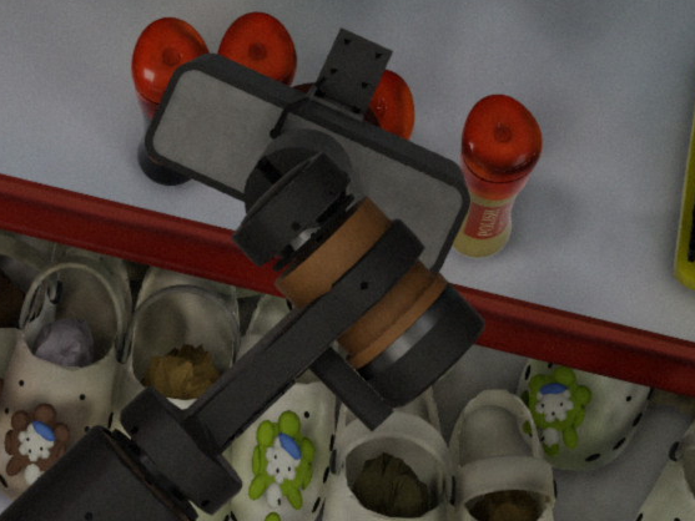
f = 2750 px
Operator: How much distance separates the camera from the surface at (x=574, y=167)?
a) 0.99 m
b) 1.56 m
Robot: b) 1.56 m
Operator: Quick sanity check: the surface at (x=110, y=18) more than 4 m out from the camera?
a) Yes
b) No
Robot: b) No
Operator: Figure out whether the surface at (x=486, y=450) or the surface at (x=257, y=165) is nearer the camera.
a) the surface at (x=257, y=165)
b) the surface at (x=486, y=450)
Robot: a) the surface at (x=257, y=165)
